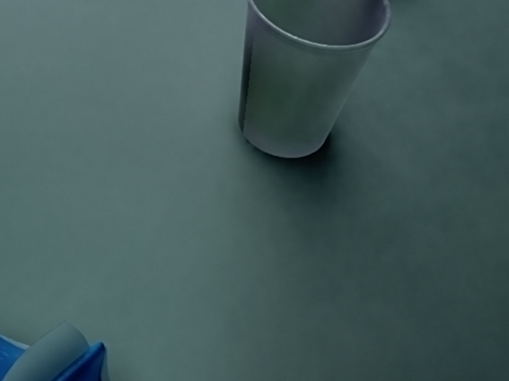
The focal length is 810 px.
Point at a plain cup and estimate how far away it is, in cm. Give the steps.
Pixel: (307, 8)
Edges: (243, 52), (367, 58)
Size in pixels = √((367 - 243)² + (58 - 52)²) = 124 px
Real size ≈ 6.3 cm
Distance = focal length × real size / size in pixels = 810 × 6.3 / 124 = 41.2 cm
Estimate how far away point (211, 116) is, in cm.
46.0
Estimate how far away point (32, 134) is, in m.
0.426
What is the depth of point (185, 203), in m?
0.421
